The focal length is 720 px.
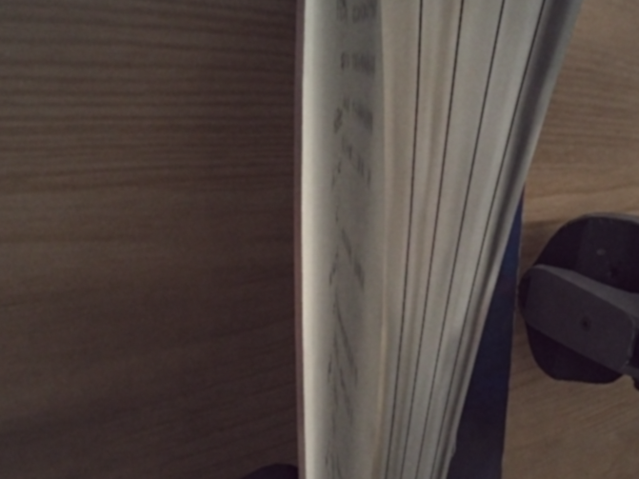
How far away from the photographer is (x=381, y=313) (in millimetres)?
83

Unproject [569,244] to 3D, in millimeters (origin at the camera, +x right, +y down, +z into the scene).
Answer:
(83, 2, 236)

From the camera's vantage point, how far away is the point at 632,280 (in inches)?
9.22

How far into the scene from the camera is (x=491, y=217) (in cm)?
8.0

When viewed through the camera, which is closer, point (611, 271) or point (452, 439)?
point (452, 439)

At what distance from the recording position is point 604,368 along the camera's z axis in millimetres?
245

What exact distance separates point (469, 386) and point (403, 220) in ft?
0.574

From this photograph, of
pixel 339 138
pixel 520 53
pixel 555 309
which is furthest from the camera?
pixel 555 309

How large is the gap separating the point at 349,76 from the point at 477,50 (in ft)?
0.162

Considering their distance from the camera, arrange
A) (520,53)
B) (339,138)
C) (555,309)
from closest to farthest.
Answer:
(520,53), (339,138), (555,309)

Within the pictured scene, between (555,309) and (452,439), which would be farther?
(555,309)

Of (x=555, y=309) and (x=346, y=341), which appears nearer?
(x=346, y=341)

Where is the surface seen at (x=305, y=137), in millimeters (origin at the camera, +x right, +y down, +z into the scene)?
(-1, -11, 78)

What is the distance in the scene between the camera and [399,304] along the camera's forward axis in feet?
0.268

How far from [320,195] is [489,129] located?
0.071 ft

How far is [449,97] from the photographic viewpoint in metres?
0.076

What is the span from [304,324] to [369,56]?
0.039 metres

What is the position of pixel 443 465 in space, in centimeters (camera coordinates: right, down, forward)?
(1.5, 2.7, 8.7)

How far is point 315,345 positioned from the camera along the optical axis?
0.090 m

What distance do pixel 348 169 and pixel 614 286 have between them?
0.153 meters

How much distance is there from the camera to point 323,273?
9.3cm

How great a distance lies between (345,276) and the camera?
0.391 ft

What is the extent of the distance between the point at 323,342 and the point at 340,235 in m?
0.036
